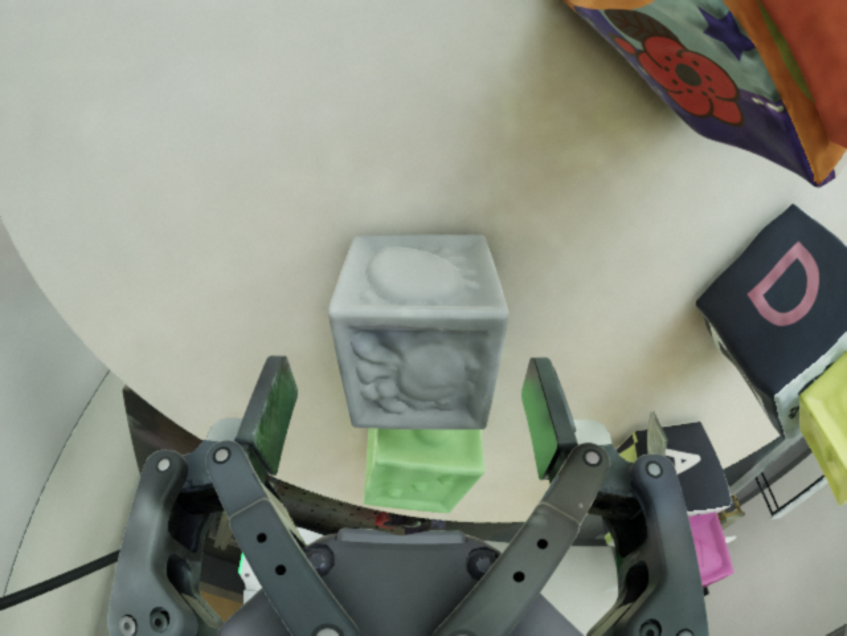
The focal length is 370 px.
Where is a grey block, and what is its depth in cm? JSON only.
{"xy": [389, 335], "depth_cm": 11.7}
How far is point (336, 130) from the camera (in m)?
0.123
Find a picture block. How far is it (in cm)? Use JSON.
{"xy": [788, 268], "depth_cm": 11.8}
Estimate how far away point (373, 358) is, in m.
0.121
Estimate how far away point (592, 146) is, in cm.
12.5
